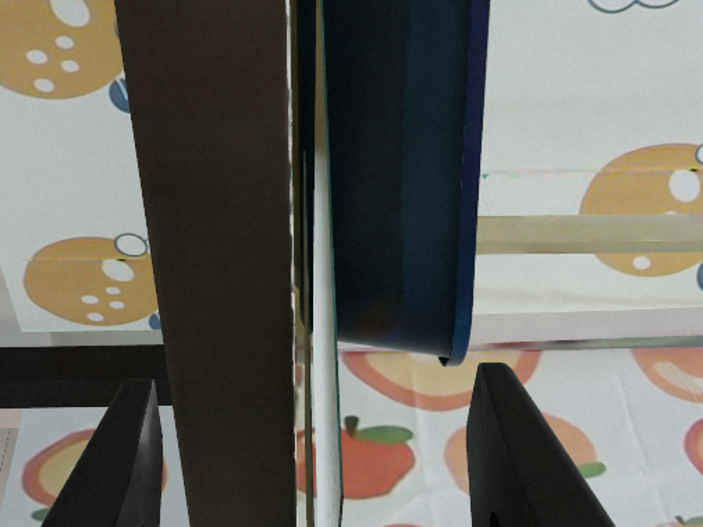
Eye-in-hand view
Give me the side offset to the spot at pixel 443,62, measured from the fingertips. Roughly 4.7 cm right for the spot at pixel 443,62.
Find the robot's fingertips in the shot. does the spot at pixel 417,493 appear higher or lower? In the shot, the spot at pixel 417,493 appears lower than the robot's fingertips.
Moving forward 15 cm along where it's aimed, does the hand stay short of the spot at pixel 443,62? Yes.
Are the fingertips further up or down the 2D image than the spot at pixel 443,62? In the 2D image, the fingertips appear further down.
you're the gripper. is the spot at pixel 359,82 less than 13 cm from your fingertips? No.
